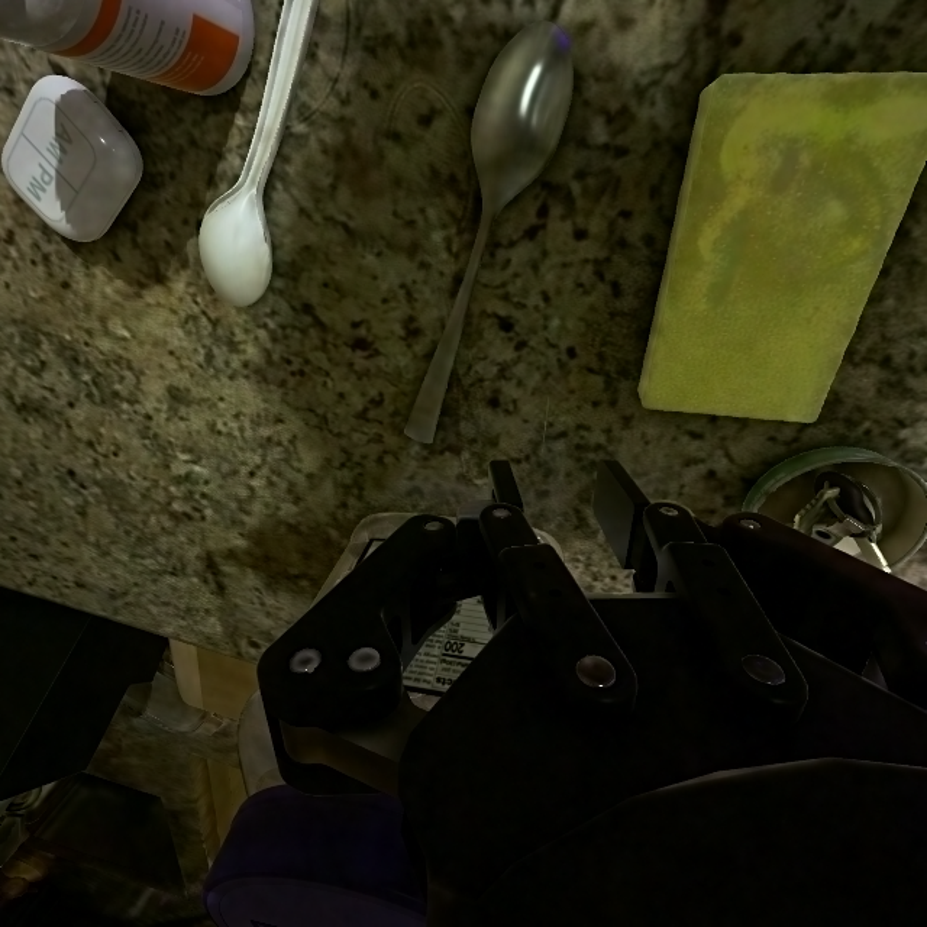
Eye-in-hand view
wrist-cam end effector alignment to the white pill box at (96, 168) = Left: 18 cm; up: 11 cm.
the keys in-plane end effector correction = Right: 14 cm; down: 2 cm.
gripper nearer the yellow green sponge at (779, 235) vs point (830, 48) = The yellow green sponge at (779, 235).
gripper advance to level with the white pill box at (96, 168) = 8 cm.
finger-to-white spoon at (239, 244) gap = 17 cm.
